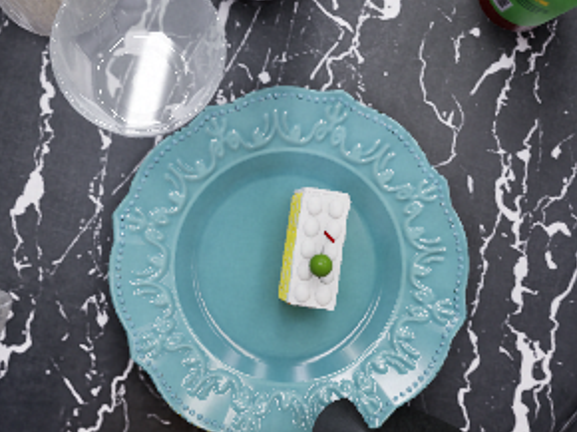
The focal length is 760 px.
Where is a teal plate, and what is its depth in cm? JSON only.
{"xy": [408, 281], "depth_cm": 44.8}
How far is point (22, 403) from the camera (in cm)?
43.9
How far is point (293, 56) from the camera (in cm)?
46.3
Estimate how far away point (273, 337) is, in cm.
44.7
